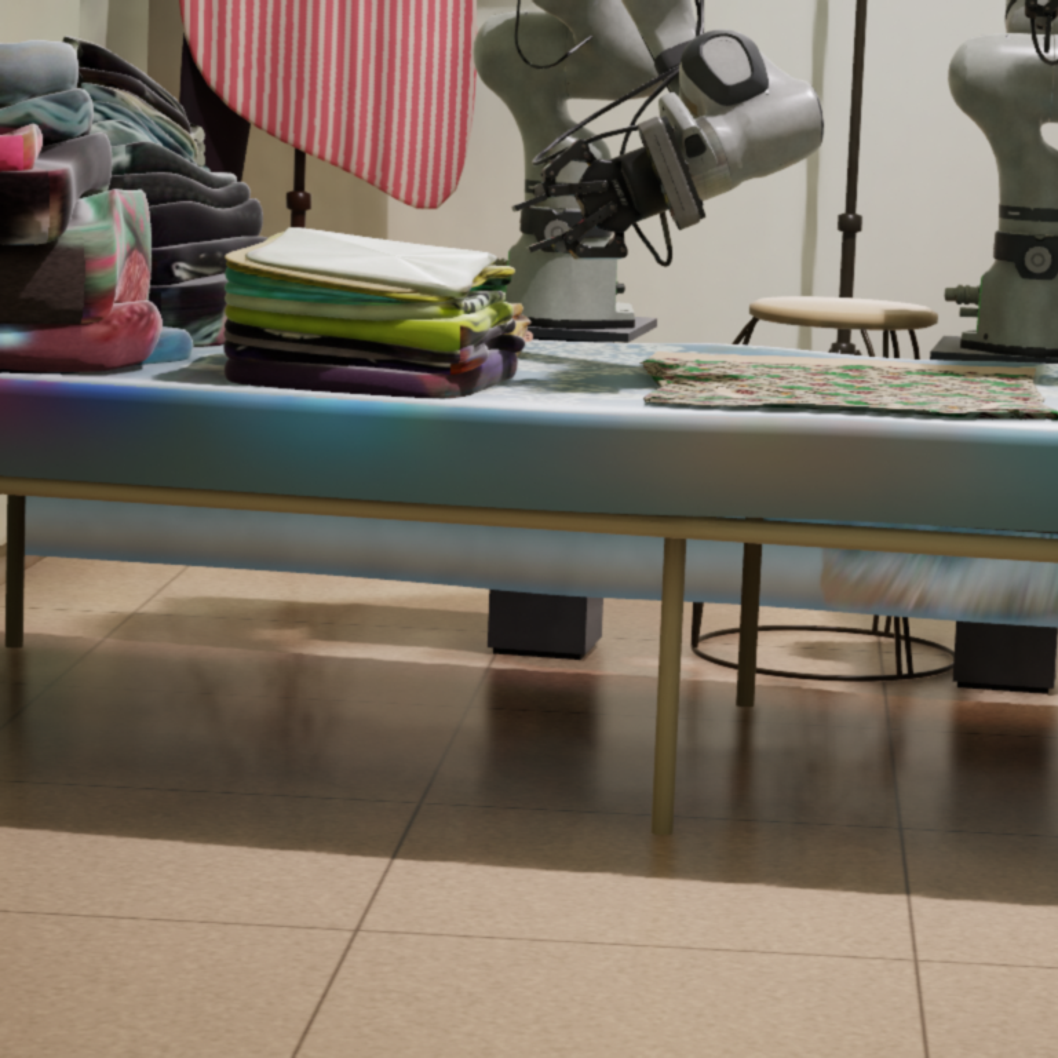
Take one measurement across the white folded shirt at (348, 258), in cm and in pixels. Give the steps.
Actual span: about 23.3 cm
Edges: (262, 247), (476, 275)
Span in pixels = sqrt((476 - 262)^2 + (275 - 247)^2) = 216 px
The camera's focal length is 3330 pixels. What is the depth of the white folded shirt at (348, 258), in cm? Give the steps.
Distance from the camera = focal length * actual span / span in pixels = 3330 * 23.3 / 216 = 359.2 cm
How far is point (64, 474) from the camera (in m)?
3.41
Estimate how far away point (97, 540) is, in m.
4.30
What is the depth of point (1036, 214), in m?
4.15
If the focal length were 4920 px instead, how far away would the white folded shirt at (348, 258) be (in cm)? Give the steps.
Distance from the camera = focal length * actual span / span in pixels = 4920 * 23.3 / 216 = 530.7 cm
